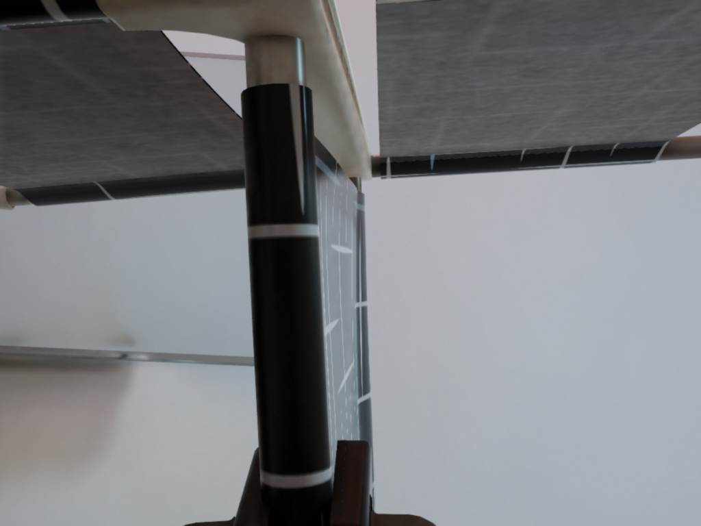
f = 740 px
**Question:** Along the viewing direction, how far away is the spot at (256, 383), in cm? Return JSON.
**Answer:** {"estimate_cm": 13.5}

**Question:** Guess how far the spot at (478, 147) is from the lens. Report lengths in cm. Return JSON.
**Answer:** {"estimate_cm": 33.4}

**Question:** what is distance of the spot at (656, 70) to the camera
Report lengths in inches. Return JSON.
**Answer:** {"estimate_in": 8.7}

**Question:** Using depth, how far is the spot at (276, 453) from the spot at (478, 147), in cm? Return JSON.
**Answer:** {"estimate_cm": 23.2}

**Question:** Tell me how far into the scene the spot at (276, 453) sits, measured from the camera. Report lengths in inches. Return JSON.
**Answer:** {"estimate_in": 5.1}

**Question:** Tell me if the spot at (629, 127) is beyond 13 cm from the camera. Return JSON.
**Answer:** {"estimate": true}

